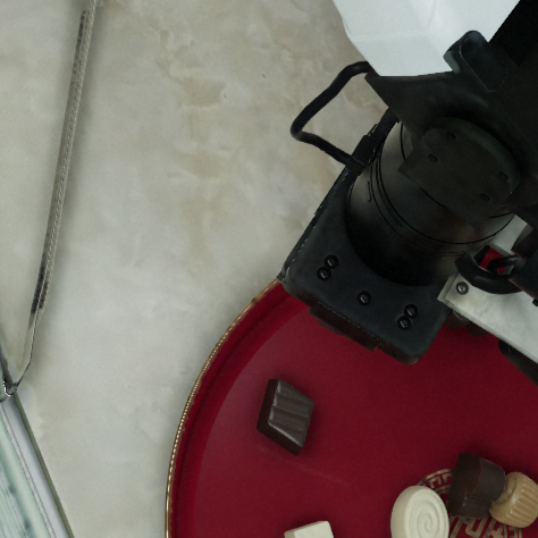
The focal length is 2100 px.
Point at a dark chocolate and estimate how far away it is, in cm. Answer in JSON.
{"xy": [282, 405], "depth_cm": 98.0}
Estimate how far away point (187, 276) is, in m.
1.00
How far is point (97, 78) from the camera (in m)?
1.01
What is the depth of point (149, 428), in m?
0.98
